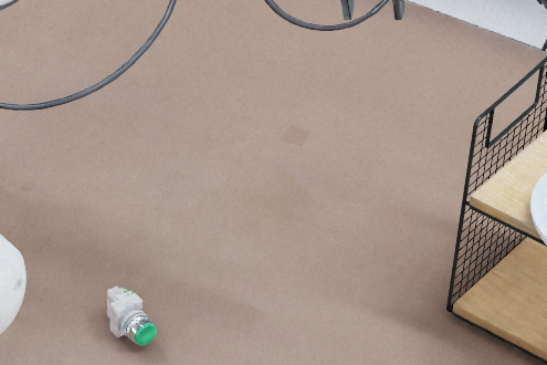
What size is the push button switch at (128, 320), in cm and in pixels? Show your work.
Real span ≈ 6.8 cm
Endpoints: (112, 287), (141, 346)
Apparent span = √((141 − 112)² + (346 − 287)²) = 66 px
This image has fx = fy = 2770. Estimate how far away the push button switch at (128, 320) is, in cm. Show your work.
Distance from the camera = focal length × real span ÷ apparent span = 2770 × 6.8 ÷ 66 = 285.4 cm
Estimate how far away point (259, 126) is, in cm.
303.3
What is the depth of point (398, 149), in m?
3.009
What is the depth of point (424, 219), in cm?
292.1
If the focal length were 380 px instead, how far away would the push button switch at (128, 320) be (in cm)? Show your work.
Distance from the camera = focal length × real span ÷ apparent span = 380 × 6.8 ÷ 66 = 39.2 cm
